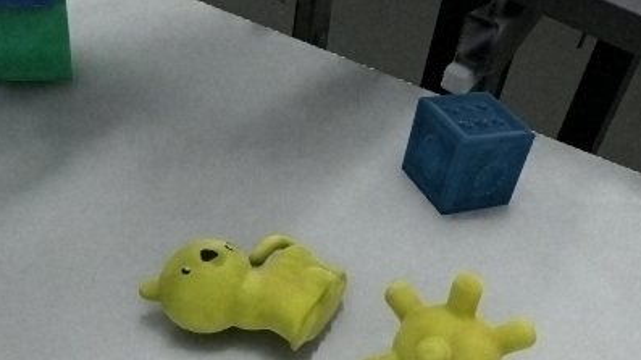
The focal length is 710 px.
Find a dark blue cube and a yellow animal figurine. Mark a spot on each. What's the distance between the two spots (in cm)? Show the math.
Dark blue cube: at (485, 159), depth ≈ 42.7 cm
Yellow animal figurine: at (201, 276), depth ≈ 31.2 cm
Offset in the image plane ≈ 16.4 cm
Depth offset = 42.7 - 31.2 = 11.5 cm
Straight-line distance = √(offset in the image plane² + depth offset²) = √(16.4² + 11.5²) = 20.0 cm
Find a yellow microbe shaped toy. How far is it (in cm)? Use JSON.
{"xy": [427, 346], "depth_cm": 27.2}
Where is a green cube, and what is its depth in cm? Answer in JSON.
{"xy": [31, 55], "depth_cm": 46.5}
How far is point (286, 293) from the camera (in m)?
0.320
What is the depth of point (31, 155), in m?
0.416
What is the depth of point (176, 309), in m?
0.315
